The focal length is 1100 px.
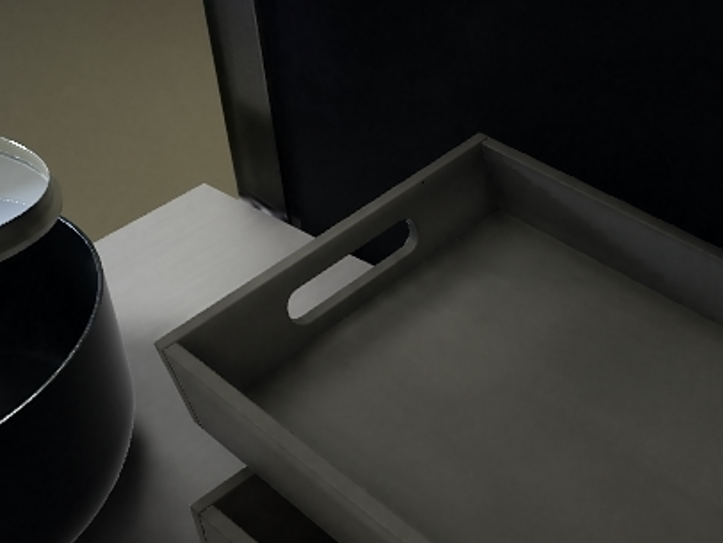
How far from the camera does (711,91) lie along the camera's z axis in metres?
0.460

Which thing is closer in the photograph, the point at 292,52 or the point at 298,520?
the point at 298,520

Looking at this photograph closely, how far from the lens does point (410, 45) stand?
58.1 centimetres

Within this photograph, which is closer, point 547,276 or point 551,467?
point 551,467

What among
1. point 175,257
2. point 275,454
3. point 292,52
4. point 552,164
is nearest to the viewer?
point 275,454

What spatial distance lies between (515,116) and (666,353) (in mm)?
148

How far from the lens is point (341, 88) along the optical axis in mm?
642

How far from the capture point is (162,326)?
2.195ft

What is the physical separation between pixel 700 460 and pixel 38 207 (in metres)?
0.292

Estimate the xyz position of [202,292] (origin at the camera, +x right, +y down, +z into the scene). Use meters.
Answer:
(-0.100, 0.013, 0.694)

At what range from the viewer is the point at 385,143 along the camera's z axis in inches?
25.03

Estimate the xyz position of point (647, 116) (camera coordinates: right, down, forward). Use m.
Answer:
(0.128, -0.069, 0.490)

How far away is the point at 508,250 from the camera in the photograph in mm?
530

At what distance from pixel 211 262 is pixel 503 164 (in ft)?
0.840

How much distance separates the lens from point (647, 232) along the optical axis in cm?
48.4

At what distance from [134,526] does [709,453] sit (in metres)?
0.276

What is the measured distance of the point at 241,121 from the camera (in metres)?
0.737
